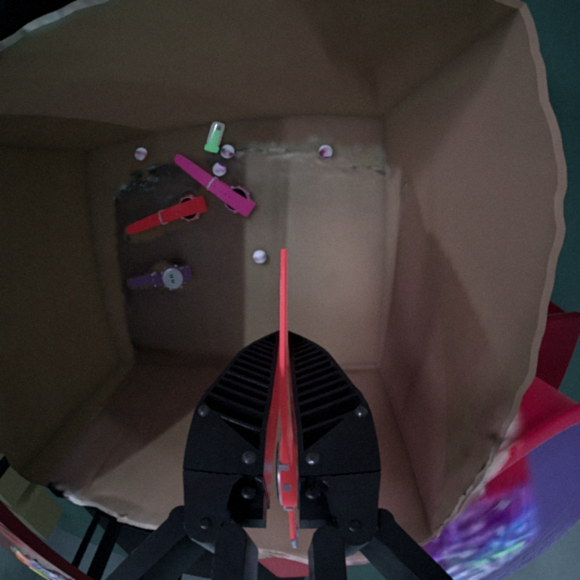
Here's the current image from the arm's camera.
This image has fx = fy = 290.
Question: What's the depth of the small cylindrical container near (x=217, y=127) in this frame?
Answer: ~34.6 centimeters

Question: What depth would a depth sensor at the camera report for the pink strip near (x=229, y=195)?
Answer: ~36.7 centimeters

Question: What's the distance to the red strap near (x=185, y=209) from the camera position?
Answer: ~37.0 centimeters

